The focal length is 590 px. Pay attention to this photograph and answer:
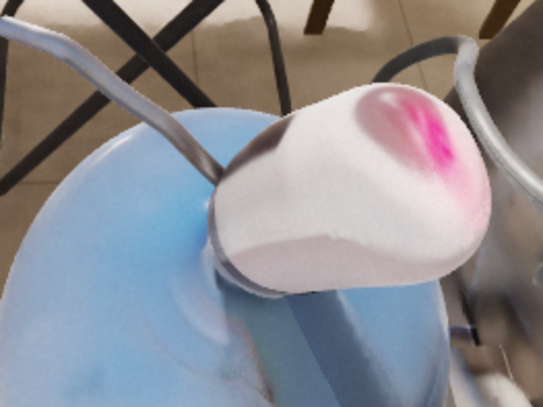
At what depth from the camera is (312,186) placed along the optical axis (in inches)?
6.68

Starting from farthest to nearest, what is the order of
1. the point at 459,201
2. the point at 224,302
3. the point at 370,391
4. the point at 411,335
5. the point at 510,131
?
the point at 510,131 > the point at 411,335 > the point at 370,391 > the point at 224,302 > the point at 459,201

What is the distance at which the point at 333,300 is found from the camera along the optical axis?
30.6 cm

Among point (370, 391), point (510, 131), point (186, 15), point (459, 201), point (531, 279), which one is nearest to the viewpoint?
point (459, 201)

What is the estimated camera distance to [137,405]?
0.282 metres

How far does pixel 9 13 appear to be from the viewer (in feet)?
3.368

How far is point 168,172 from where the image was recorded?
1.110 feet

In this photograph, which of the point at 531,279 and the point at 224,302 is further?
the point at 531,279

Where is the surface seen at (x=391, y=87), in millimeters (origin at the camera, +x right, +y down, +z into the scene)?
(36, -35, 178)

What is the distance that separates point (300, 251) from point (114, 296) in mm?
148

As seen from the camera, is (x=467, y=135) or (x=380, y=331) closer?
(x=467, y=135)

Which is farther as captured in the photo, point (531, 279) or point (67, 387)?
point (531, 279)

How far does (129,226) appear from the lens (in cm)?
31.9

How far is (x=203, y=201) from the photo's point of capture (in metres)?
0.313

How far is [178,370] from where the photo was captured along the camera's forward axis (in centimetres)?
28.2

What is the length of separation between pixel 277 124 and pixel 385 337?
171 mm

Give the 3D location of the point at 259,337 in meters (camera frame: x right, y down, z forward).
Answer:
(-0.006, 0.065, 0.283)

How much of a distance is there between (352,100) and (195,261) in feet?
0.464

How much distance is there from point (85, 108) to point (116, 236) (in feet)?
1.446

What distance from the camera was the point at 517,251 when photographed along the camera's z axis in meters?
0.455

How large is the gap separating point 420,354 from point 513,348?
0.538ft

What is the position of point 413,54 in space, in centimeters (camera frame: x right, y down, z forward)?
(11.3, -11.8, 47.2)

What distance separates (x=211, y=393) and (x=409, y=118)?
17.4 centimetres
